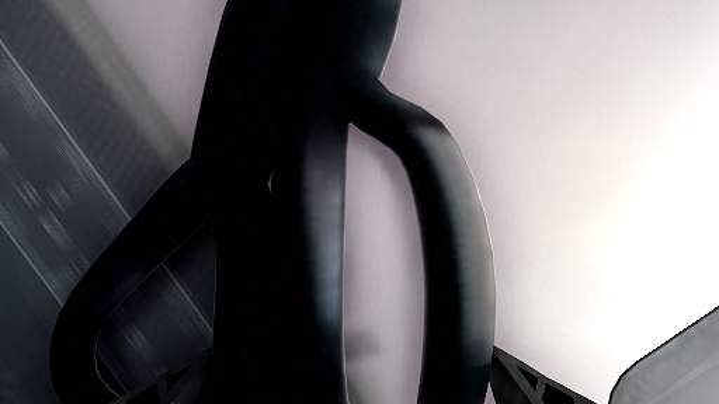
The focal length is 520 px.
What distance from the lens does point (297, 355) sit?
9.7cm

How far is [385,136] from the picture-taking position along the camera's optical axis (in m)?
0.098

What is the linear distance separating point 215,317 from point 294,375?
19 millimetres

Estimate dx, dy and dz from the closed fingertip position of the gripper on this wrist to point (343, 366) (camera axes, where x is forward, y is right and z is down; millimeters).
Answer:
(-6, -2, 0)

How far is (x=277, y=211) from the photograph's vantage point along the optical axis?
0.097 metres

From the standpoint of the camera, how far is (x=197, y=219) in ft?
0.323

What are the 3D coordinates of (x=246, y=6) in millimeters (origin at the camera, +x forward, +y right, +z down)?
(94, -21, -36)

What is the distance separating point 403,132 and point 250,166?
0.029 meters

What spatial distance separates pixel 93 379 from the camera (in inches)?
4.00

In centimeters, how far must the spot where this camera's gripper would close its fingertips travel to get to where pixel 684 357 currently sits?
7.7

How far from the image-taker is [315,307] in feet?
0.317

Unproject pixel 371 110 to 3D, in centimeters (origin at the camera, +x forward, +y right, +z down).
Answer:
(9.7, 0.2, -1.7)

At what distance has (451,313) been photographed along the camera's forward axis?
0.320ft

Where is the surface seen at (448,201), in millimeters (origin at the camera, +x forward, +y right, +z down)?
(96, 17, 0)

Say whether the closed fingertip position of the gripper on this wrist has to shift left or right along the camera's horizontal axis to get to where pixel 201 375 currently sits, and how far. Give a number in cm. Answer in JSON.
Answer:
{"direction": "left", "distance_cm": 2.8}

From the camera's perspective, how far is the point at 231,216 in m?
0.096

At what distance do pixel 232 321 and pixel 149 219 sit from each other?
25 mm

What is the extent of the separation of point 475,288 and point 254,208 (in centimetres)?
4.4

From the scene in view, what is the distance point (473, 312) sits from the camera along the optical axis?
0.319ft

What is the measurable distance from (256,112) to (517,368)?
0.225 ft
